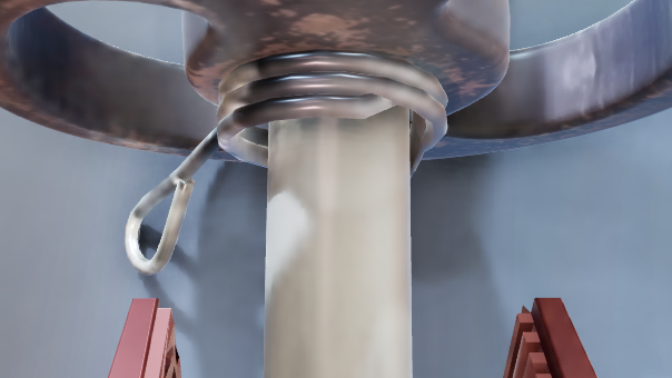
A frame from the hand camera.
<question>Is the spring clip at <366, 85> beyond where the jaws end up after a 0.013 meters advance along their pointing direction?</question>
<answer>yes</answer>
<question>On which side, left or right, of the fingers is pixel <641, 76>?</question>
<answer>right</answer>
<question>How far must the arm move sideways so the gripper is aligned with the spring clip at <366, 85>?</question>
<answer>0.004 meters to the right</answer>
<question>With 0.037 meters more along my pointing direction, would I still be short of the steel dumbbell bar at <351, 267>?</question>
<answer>no</answer>
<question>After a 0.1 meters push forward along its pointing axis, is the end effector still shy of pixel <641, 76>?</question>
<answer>no</answer>
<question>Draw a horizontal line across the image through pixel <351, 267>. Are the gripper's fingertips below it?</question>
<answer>yes</answer>
